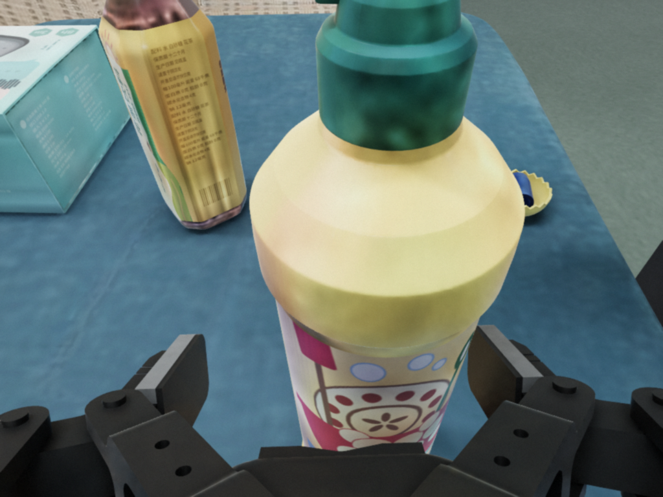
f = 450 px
Comparing point [230, 76] with the yellow bottle located at [341, 223], the object at greater depth is point [230, 76].
Point [61, 367] lies at roughly 0.277 meters from the camera.
Of point [325, 424] and point [415, 121], the one sitting further away is point [325, 424].
The estimated depth of point [314, 167] from the camera is 0.085 meters.
The depth at point [87, 57] is 0.407 meters.
Point [125, 282] is at a depth of 0.323 meters.
